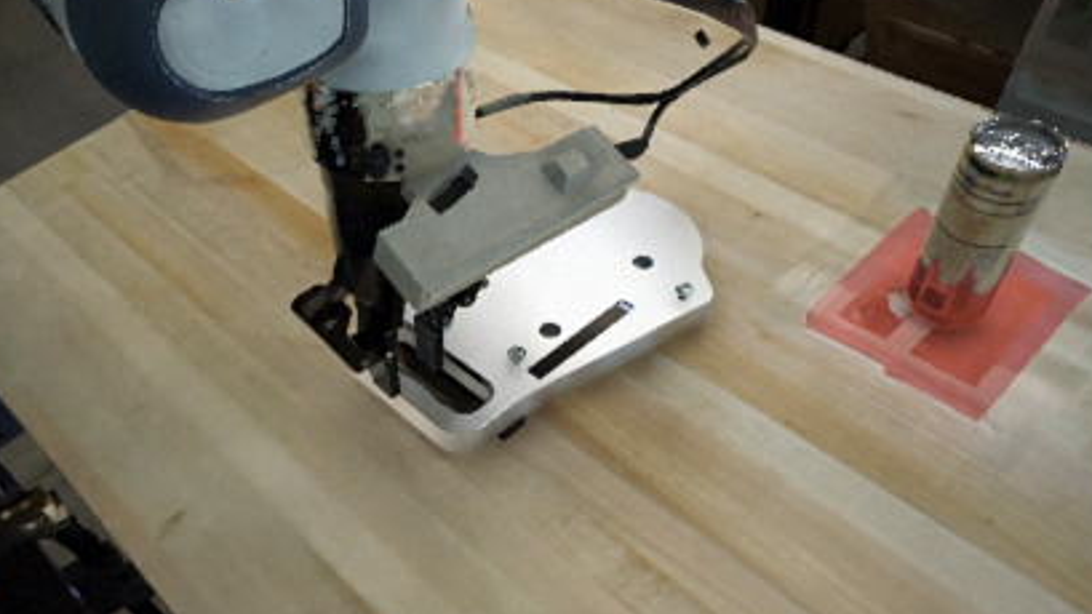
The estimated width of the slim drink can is 5.2 cm.
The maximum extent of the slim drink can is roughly 13.7 cm.
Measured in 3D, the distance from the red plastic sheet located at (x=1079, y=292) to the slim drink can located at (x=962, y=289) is 11.3 cm.
